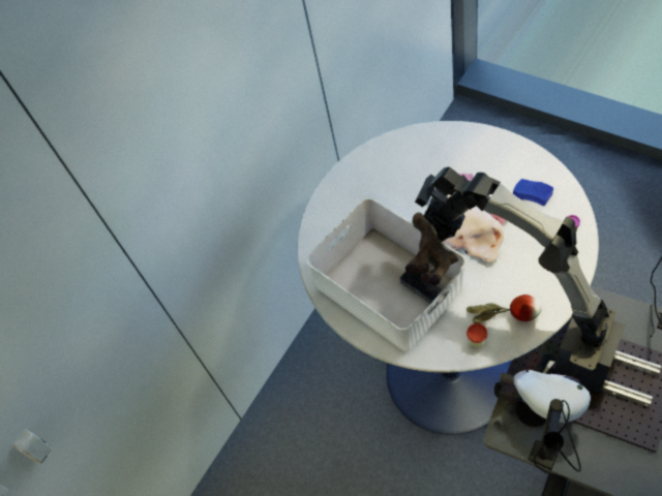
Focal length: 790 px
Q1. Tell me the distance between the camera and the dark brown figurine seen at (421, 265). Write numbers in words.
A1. Two hundred twelve centimetres

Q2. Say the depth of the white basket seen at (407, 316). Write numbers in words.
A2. Two hundred thirty-one centimetres

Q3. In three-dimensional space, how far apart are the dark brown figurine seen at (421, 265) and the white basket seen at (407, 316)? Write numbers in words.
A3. Twenty-five centimetres

